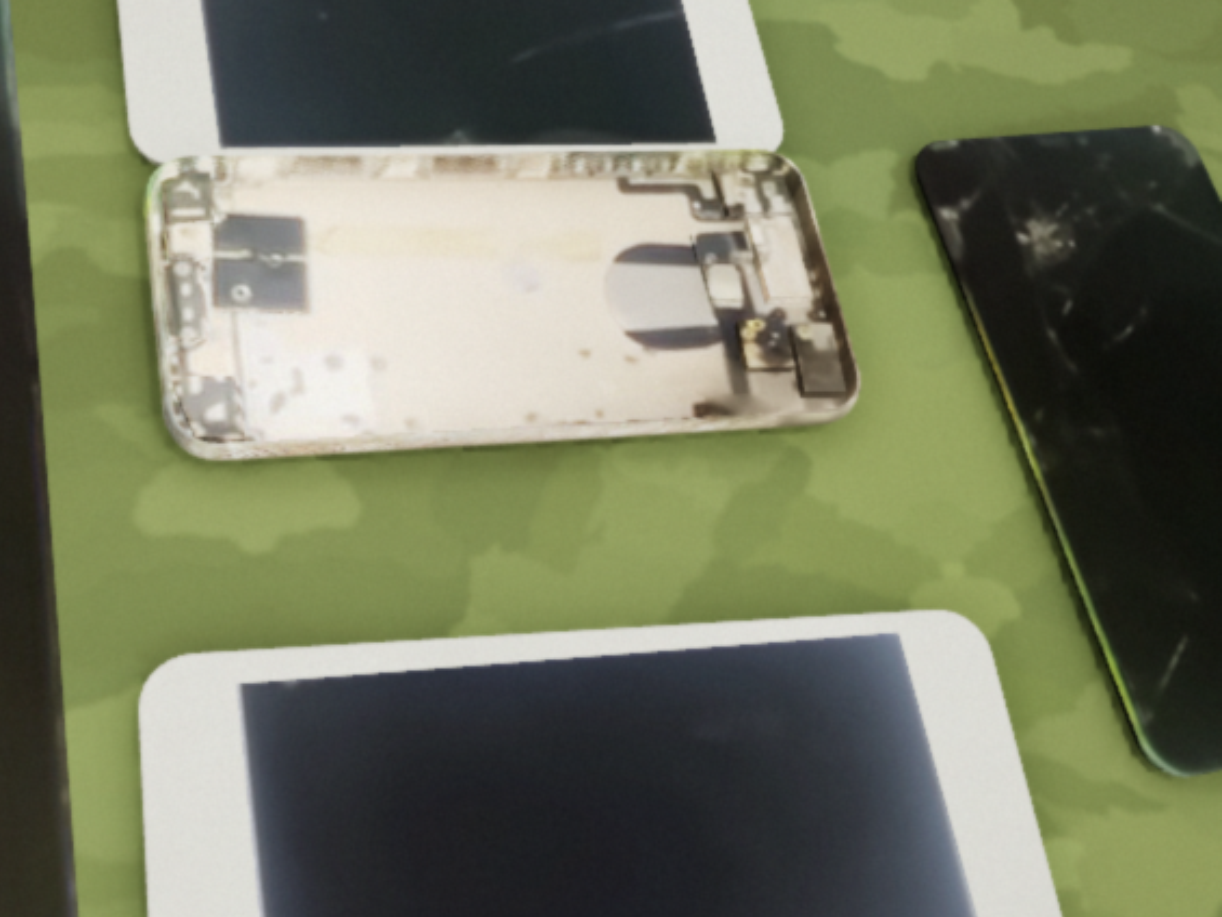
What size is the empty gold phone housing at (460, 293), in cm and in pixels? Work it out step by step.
Physical size ≈ 14.0 cm
Edges: (153, 311), (829, 272)
Size in the image = √((829 − 153)² + (311 − 272)²) = 677 px
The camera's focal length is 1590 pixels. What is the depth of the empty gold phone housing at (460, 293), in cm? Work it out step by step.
Depth = focal length × physical size / size in the image = 1590 × 14.0 / 677 = 32.9 cm
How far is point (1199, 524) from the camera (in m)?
0.33
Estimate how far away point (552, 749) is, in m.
0.28
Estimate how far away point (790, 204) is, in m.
0.34
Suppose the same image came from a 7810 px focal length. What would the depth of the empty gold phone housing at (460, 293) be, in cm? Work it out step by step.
Depth = focal length × physical size / size in the image = 7810 × 14.0 / 677 = 161.5 cm
